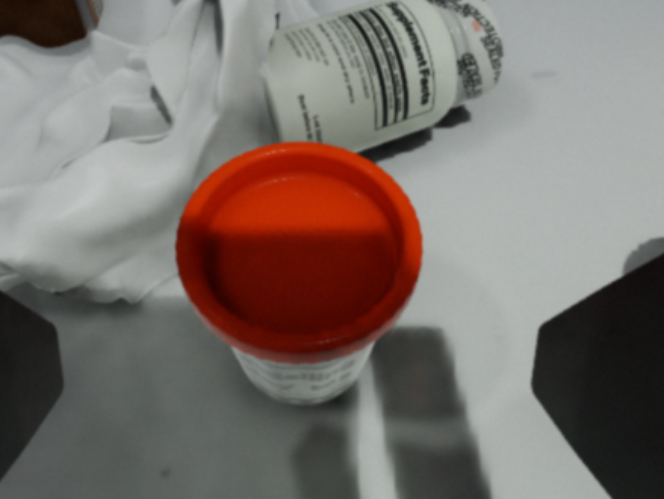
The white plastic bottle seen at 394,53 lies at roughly 16 centimetres from the camera.
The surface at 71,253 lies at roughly 14 centimetres from the camera.
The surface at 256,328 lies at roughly 10 centimetres from the camera.
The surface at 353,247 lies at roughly 12 centimetres from the camera.
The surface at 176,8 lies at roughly 17 centimetres from the camera.
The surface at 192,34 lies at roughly 16 centimetres from the camera.
